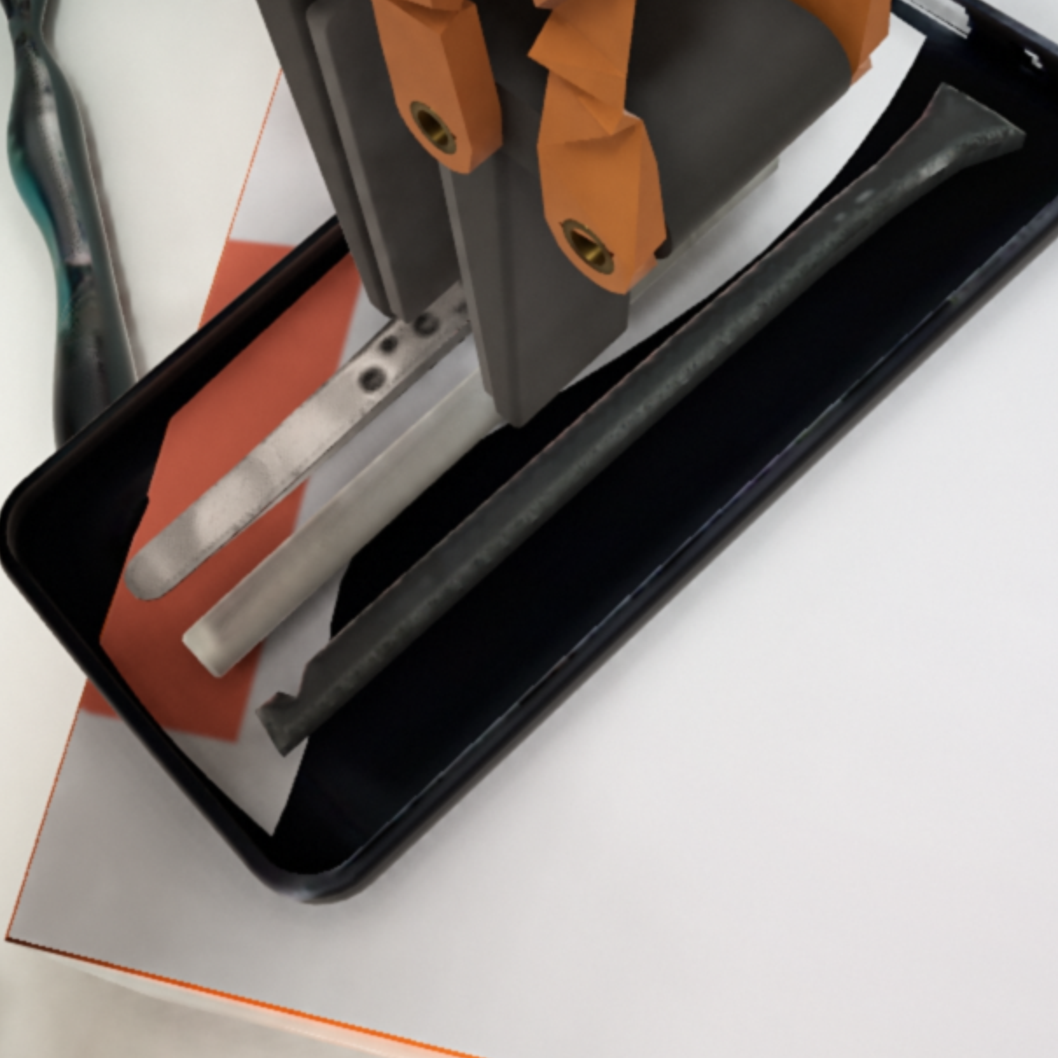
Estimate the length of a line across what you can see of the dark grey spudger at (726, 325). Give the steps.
Real size ≈ 14.1 cm
Edge pixels: (256, 715), (989, 108)
Size in pixels = √((989 - 256)² + (715 - 108)²) = 952 px
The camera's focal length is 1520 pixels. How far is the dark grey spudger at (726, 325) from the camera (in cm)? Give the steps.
Distance = focal length · real size / size in pixels = 1520 · 14.1 / 952 = 22.5 cm
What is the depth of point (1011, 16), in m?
0.240
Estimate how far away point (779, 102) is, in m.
0.126
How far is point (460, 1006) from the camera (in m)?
0.191
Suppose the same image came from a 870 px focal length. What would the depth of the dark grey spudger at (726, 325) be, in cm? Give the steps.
Distance = focal length · real size / size in pixels = 870 · 14.1 / 952 = 12.9 cm
